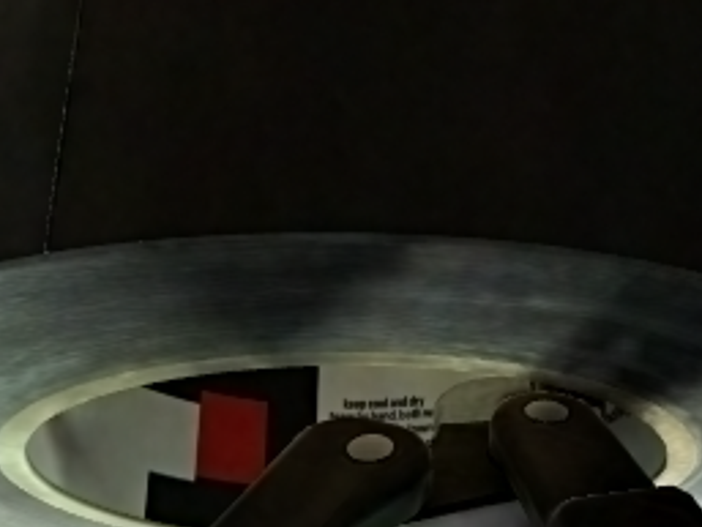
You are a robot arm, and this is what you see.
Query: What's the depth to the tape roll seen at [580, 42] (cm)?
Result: about 10.1 centimeters
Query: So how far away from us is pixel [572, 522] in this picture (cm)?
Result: about 9.8 centimeters
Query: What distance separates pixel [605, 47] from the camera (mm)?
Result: about 102 millimeters
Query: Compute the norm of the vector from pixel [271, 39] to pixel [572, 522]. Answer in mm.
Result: about 47 millimeters
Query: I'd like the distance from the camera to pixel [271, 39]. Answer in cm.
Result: about 9.8 centimeters
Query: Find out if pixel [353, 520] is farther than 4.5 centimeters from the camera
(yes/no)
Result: yes
